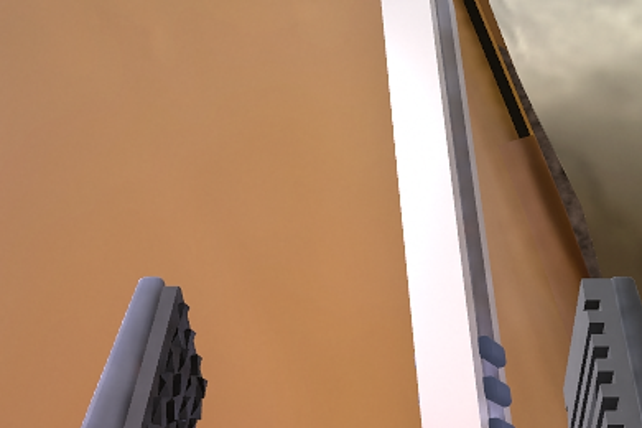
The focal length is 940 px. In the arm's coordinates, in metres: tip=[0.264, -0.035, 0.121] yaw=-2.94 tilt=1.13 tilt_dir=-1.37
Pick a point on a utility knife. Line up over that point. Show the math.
Utility knife: at (469, 349)
Going straight down, the gripper lands at: (395, 399)
Offset right in the image ≈ 0.013 m
Offset up in the image ≈ 0.003 m
Image right, in the arm's axes = (cos(yaw), sin(yaw)) = (cos(-2.94), sin(-2.94)) = (-0.980, -0.200)
Image up, in the arm's axes = (-sin(yaw), cos(yaw)) = (0.200, -0.980)
Move = offset right × image right + offset up × image up = 0.013 × (-0.980, -0.200) + 0.003 × (0.200, -0.980) = (-0.012, -0.006) m
New position = tip + move = (0.264, -0.035) + (-0.012, -0.006) = (0.252, -0.041) m
Length of the move = √((-0.012)² + (-0.006)²) = 0.013 m
Lined up before the move (within 0.02 m)? 0.013 < 0.02, so yes
